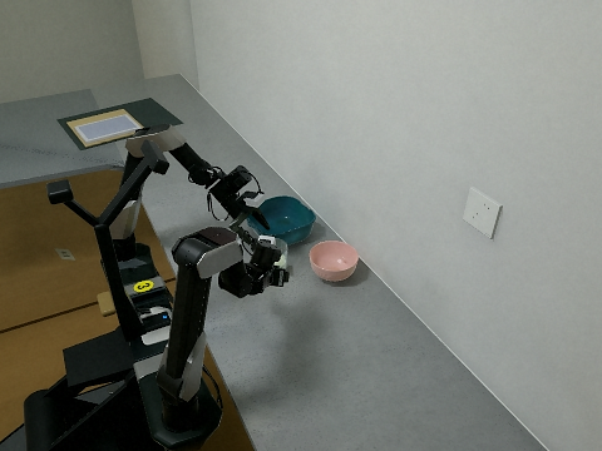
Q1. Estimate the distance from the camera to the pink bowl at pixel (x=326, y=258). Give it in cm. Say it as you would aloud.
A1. One hundred sixty-one centimetres.

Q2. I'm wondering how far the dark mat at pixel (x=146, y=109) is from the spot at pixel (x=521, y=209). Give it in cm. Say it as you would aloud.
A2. Two hundred fifteen centimetres.

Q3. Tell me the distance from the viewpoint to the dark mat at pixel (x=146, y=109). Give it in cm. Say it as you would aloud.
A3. Two hundred sixty-five centimetres.

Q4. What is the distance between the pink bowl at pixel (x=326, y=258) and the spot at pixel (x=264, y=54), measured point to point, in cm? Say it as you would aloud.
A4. Eighty-four centimetres.

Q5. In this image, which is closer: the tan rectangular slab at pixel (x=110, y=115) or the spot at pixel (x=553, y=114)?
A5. The spot at pixel (x=553, y=114).

